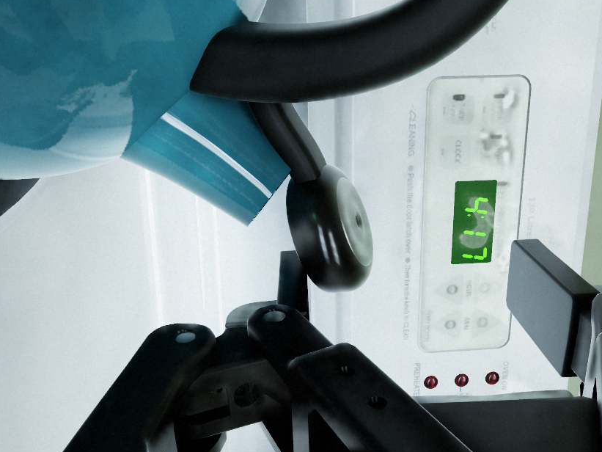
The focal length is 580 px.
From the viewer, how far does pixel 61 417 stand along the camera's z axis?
10.45 inches

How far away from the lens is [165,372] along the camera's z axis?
10.3 centimetres

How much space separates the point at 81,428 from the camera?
90 millimetres

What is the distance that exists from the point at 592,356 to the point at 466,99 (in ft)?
0.640

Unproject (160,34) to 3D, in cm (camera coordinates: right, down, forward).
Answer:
(-2.9, -4.0, 11.9)

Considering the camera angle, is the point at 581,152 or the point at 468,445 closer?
the point at 468,445

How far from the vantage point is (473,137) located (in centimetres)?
29.0

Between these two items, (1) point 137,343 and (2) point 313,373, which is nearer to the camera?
(2) point 313,373

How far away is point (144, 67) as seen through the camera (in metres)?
0.122

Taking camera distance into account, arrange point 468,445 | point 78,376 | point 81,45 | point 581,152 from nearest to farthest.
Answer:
point 468,445, point 81,45, point 78,376, point 581,152

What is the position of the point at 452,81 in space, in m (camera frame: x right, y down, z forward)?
(0.074, -0.070, 0.282)

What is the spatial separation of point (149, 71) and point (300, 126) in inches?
1.81

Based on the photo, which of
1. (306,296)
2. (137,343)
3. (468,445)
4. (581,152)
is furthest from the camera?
(137,343)

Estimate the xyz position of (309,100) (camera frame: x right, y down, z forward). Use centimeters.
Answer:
(0.2, -3.1, 14.2)

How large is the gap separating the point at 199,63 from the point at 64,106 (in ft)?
0.119

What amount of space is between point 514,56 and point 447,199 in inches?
2.96

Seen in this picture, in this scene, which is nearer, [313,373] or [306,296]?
[313,373]

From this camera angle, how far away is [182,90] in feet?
0.468

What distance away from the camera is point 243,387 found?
0.120 m

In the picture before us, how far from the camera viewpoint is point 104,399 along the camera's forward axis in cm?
9.7

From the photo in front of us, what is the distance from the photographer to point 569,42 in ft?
0.931

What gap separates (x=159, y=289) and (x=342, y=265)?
221 mm

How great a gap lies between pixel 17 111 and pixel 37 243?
0.150 meters
